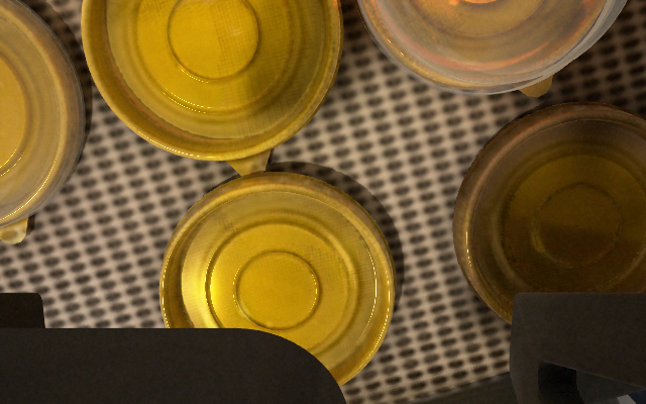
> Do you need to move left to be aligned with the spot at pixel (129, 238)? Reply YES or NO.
YES
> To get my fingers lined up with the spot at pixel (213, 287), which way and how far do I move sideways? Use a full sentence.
Laterally, the spot at pixel (213, 287) lies away from the gripper tips by 2.4 cm left.
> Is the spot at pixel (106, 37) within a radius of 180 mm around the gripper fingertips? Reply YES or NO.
YES
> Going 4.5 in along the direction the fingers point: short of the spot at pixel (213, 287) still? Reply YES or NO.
NO
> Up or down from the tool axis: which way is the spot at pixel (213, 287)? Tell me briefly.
The gripper should go down.
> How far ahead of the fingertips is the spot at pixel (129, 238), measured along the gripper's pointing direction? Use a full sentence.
In the gripper's forward direction, the gap from the tips to the spot at pixel (129, 238) measures 8.4 cm.
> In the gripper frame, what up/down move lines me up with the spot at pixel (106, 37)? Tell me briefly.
Shift 4.8 cm up.
